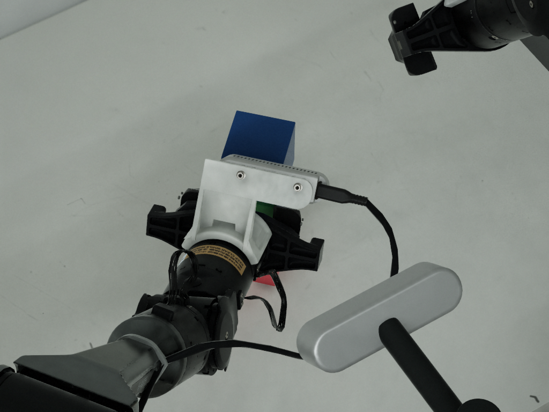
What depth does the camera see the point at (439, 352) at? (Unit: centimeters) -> 148 cm
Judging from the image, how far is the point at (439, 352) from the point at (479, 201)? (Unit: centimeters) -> 16 cm
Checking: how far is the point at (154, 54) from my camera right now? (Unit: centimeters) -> 167 cm
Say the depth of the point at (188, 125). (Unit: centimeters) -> 162 cm
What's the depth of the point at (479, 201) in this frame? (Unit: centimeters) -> 157 cm
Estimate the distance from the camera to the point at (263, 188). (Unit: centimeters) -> 132 cm
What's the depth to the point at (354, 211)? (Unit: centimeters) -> 156 cm
